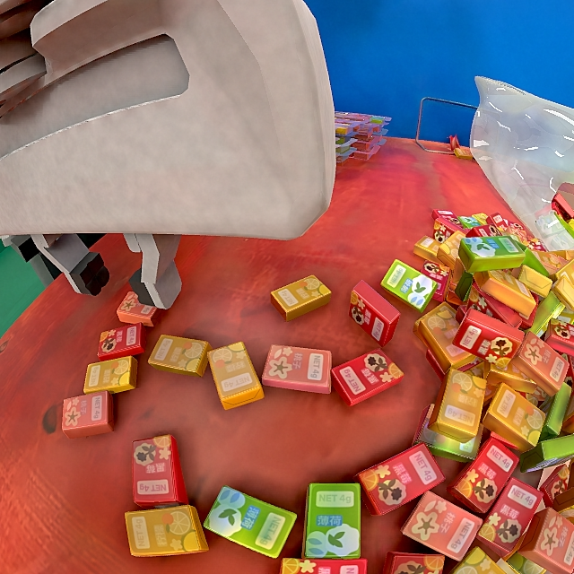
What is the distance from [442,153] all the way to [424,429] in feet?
1.319

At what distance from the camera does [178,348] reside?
0.120 m

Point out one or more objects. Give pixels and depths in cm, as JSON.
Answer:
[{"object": "loose yellow packet", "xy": [300, 292], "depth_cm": 14.2}, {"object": "pink box", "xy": [426, 523], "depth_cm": 6.2}, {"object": "loose red packet", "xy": [374, 367], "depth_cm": 10.8}, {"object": "green box", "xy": [270, 528], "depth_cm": 6.6}, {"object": "small red box", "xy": [417, 462], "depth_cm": 7.8}]

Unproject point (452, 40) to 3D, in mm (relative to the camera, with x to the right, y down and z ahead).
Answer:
(238, -354, 264)

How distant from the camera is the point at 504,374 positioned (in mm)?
88

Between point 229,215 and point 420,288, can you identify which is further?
point 420,288

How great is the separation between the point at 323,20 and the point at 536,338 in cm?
43.9

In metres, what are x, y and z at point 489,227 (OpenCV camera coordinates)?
(0.112, -0.033, 0.132)

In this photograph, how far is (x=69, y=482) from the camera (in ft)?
0.248

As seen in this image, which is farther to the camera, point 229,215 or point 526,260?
point 526,260

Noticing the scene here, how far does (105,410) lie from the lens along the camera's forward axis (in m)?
0.096

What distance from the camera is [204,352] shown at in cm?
11.9

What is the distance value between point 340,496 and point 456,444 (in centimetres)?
4.5

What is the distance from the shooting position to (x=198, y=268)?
0.569 ft

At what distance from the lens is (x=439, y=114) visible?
351 millimetres

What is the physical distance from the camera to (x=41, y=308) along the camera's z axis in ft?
0.505

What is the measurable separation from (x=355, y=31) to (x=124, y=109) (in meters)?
0.413

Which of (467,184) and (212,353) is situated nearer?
(212,353)
